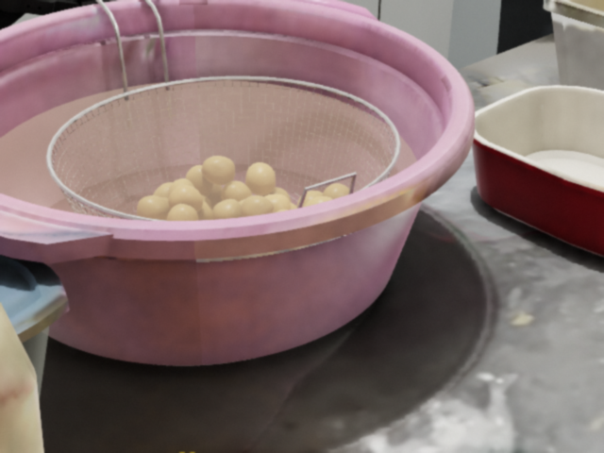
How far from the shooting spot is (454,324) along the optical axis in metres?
0.707

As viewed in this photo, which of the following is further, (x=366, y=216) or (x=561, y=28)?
(x=561, y=28)

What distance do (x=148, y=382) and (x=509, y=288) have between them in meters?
0.261

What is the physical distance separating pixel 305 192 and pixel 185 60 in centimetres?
27.1

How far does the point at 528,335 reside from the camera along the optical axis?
2.278 feet

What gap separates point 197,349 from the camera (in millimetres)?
639

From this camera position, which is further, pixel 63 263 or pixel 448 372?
pixel 448 372

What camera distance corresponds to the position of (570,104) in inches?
35.75

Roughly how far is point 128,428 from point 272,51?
35.8 cm

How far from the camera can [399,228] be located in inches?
26.00

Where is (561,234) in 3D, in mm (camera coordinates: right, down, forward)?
(193, 6, 791)

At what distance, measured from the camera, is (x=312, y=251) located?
0.601 meters

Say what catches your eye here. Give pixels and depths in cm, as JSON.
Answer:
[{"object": "wire frying basket", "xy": [77, 117], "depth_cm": 78.9}]

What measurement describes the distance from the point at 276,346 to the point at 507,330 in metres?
0.157

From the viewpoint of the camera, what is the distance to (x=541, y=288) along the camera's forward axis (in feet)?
2.441

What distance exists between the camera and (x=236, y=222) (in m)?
0.559

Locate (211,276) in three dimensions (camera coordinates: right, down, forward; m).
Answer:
(-0.050, 0.027, 0.590)
